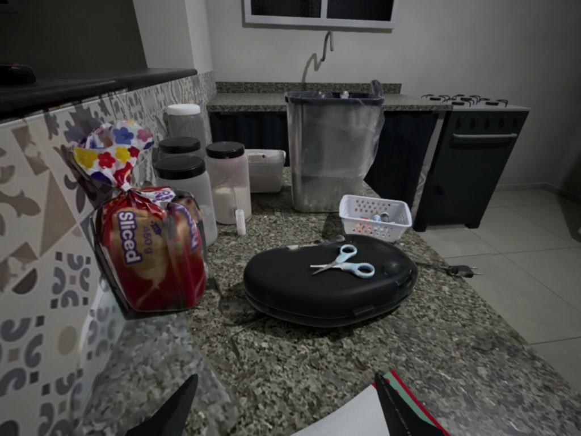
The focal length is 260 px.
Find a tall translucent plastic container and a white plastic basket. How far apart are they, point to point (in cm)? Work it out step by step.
Tall translucent plastic container: pixel (320, 155), depth ≈ 61.1 cm
White plastic basket: pixel (394, 212), depth ≈ 63.9 cm
Offset across the image ≈ 22.5 cm
Depth offset = 63.9 − 61.1 = 2.8 cm
Total distance = √(offset across the image² + depth offset²) = √(22.5² + 2.8²) = 22.7 cm
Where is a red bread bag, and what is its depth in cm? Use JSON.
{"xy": [136, 252], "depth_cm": 34.3}
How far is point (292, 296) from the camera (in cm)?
35.7
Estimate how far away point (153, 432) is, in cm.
9.4
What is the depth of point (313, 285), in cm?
36.5
